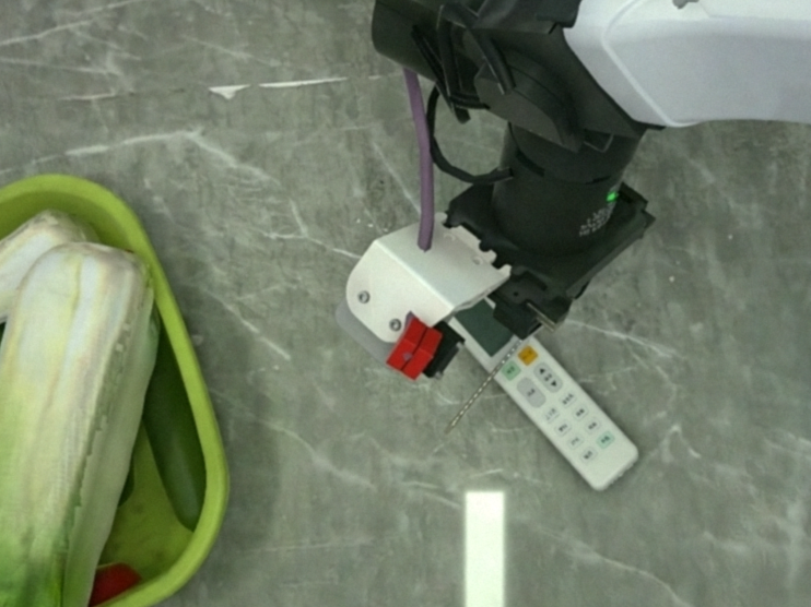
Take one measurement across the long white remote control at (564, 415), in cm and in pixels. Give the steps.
Real size ≈ 3.5 cm
Opposite edges: (545, 434), (587, 395)
Size in the image = √((587 − 545)² + (434 − 395)²) = 57 px
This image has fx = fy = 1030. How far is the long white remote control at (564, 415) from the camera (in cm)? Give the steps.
Distance from the camera = focal length × real size ÷ size in the image = 1030 × 3.5 ÷ 57 = 63.2 cm
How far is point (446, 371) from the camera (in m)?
0.656
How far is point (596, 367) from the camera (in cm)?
64.0
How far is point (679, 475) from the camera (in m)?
0.620
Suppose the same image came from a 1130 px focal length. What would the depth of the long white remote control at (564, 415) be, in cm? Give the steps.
Distance from the camera = focal length × real size ÷ size in the image = 1130 × 3.5 ÷ 57 = 69.4 cm
